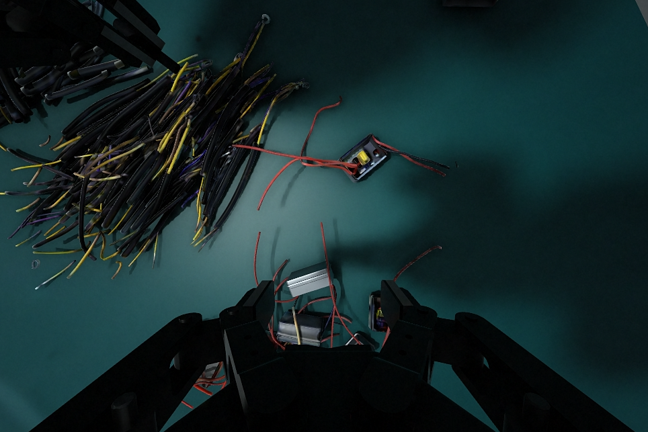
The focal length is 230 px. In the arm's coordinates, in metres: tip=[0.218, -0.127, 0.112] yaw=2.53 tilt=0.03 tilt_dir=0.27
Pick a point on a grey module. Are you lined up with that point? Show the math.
Grey module: pixel (299, 283)
Where the gripper would land: (328, 252)
Gap right in the picture ≈ -0.029 m
Gap up in the picture ≈ -0.024 m
Picture right, in the arm's axes = (cos(yaw), sin(yaw)) = (cos(2.53), sin(2.53)) = (-0.819, 0.574)
Picture up, in the arm's axes = (-sin(yaw), cos(yaw)) = (-0.574, -0.819)
Move = gap right × picture right + gap up × picture up = -0.029 × (-0.819, 0.574) + (-0.024) × (-0.574, -0.819) = (0.038, 0.003) m
Target = tip + move = (0.218, -0.127) + (0.038, 0.003) = (0.256, -0.124) m
Length of the move = √(0.038² + 0.003²) = 0.038 m
Lined up (within 0.02 m)? 0.038 ≥ 0.02, so no
